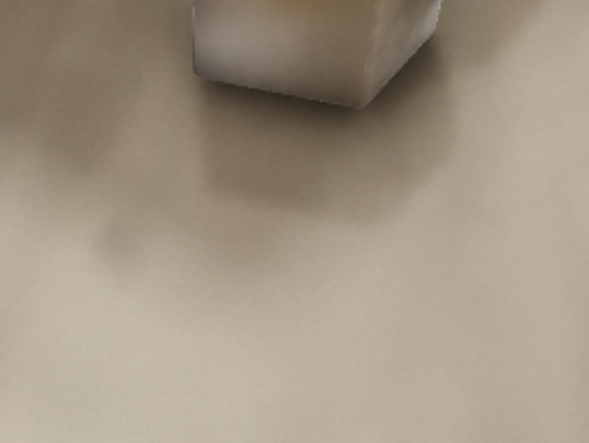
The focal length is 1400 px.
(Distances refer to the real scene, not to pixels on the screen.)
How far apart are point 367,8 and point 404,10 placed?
0.015 meters

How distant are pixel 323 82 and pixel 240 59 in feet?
0.054

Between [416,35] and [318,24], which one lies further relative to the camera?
[416,35]

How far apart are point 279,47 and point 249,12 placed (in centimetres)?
1.1

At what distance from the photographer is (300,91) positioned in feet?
0.889

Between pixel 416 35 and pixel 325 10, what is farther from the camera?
pixel 416 35

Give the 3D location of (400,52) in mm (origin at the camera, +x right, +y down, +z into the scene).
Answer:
(20, -33, 270)

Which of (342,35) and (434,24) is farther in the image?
(434,24)

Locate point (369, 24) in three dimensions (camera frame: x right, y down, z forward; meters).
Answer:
(0.013, -0.035, 0.249)

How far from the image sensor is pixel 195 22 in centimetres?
25.9

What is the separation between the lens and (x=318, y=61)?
261 mm

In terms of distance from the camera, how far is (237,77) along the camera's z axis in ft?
0.890

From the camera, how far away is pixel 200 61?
0.269 metres

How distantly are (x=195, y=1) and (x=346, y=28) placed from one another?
0.028m

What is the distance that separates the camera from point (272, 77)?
269 mm

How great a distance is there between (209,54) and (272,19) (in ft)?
0.061

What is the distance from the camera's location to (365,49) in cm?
25.5

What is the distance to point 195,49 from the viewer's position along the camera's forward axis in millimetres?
266

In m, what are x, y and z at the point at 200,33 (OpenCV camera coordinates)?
(-0.018, -0.035, 0.261)

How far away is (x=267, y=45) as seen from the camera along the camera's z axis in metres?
0.260
